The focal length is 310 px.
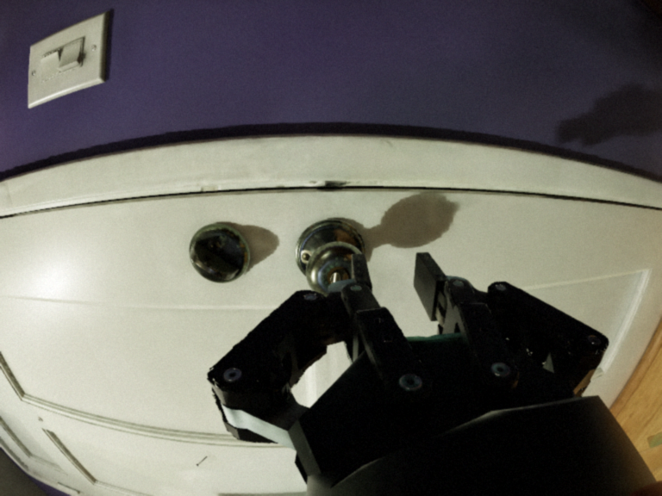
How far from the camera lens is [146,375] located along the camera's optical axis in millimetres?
368

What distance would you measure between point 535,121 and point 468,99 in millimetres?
92

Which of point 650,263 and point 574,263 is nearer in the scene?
point 574,263

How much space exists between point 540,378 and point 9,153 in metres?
0.509

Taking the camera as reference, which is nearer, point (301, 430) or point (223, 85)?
point (301, 430)

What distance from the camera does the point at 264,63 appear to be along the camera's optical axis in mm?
232

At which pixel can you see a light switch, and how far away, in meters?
[60, 84], 0.200 meters

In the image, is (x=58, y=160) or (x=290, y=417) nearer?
(x=290, y=417)

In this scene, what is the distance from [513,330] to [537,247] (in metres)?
0.281

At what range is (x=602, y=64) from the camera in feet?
0.784

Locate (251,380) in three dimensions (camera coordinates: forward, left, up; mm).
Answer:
(75, 21, -35)

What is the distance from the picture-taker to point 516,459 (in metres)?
0.029

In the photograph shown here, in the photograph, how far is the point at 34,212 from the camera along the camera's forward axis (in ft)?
0.832

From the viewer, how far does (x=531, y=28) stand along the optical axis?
22.7 cm

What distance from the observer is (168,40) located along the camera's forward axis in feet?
0.694

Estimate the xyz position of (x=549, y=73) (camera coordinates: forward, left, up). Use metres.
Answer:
(0.247, -0.248, 0.198)

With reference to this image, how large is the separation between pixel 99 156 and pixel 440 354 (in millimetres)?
323

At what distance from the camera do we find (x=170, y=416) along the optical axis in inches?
15.91
